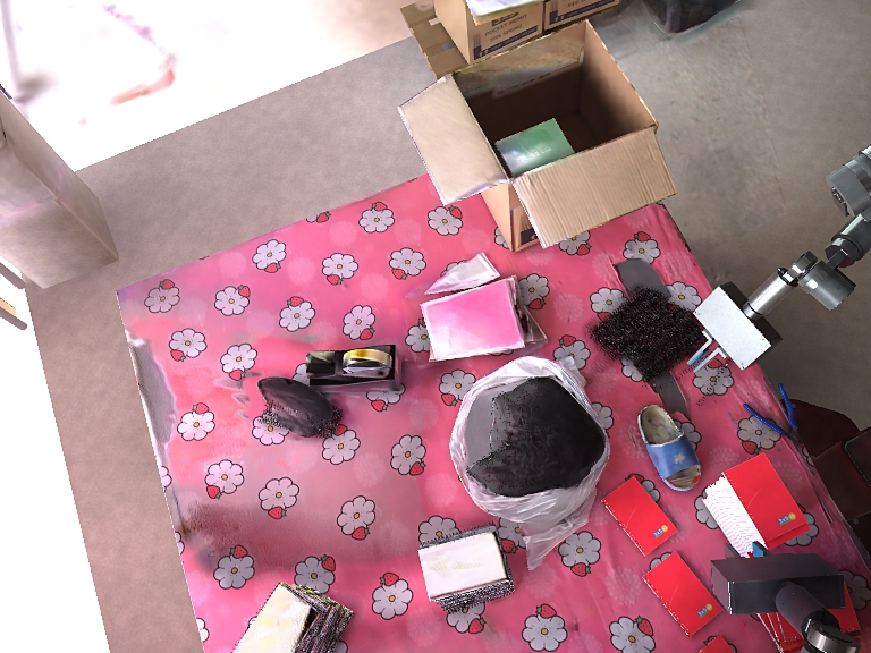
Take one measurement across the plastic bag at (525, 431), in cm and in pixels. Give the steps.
Real span ≈ 32.8 cm
Endpoints: (481, 378), (589, 510)
Span in the image = √((589 - 481)² + (510 - 378)²) = 171 px
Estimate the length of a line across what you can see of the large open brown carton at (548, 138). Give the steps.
Real span ≈ 44.5 cm
Endpoints: (435, 186), (642, 100)
Span in the image = √((642 - 435)² + (186 - 100)²) = 224 px
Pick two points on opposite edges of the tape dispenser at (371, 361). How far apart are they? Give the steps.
Real span ≈ 9.5 cm
Endpoints: (343, 361), (391, 361)
Span in the image = 391 - 343 = 48 px
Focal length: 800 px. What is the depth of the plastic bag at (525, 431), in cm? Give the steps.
Depth = focal length · real span / span in the image = 800 · 32.8 / 171 = 153.5 cm
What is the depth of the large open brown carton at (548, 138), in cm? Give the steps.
Depth = focal length · real span / span in the image = 800 · 44.5 / 224 = 158.9 cm
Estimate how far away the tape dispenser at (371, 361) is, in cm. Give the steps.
Depth = focal length · real span / span in the image = 800 · 9.5 / 48 = 158.3 cm
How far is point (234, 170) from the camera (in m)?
2.945
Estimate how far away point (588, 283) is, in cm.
173.4
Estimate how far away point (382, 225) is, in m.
1.837
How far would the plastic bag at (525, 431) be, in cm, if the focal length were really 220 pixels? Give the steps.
Depth = focal length · real span / span in the image = 220 · 32.8 / 171 = 42.2 cm
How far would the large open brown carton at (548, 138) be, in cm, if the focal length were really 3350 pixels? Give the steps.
Depth = focal length · real span / span in the image = 3350 · 44.5 / 224 = 665.5 cm
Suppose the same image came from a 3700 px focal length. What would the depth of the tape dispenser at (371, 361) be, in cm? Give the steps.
Depth = focal length · real span / span in the image = 3700 · 9.5 / 48 = 732.3 cm
